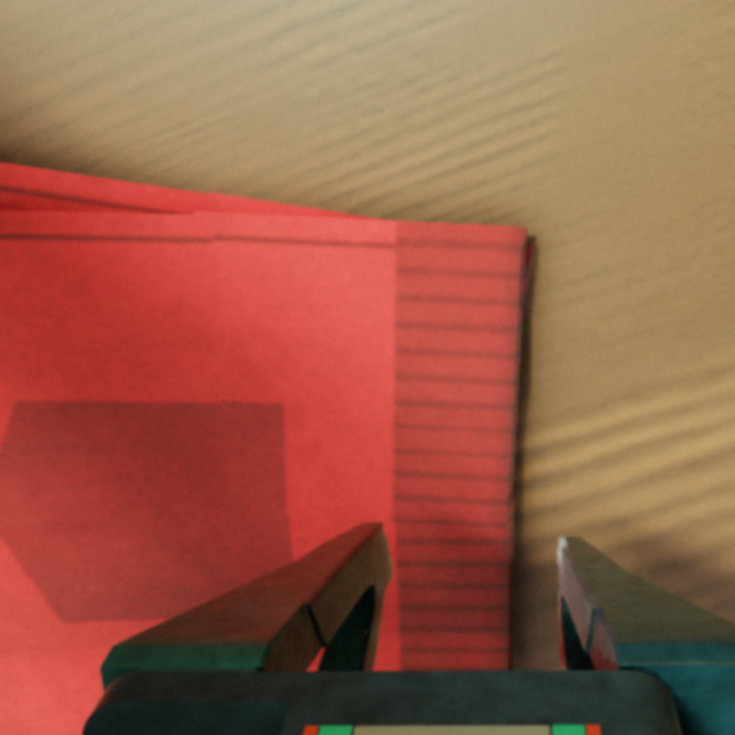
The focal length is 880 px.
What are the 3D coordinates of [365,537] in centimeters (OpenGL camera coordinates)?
(0.1, -3.2, -17.5)

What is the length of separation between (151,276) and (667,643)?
0.160 m

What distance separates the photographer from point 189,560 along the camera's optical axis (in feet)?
0.845

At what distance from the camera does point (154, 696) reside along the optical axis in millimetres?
112

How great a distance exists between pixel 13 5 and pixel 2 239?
0.182 ft

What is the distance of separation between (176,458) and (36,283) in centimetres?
5.6

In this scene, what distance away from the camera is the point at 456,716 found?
10.3cm

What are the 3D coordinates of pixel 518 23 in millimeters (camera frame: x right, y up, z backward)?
(36, 82, -202)

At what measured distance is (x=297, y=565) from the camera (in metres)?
0.157

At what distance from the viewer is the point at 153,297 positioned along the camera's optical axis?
231mm

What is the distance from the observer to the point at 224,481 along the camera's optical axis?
0.812 ft

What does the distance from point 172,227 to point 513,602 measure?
0.462ft

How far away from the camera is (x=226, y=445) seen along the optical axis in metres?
0.243

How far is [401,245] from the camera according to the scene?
0.710 feet

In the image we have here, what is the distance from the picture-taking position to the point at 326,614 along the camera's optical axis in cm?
14.4

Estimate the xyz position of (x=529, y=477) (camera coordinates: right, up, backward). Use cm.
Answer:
(4.6, -3.0, -24.3)
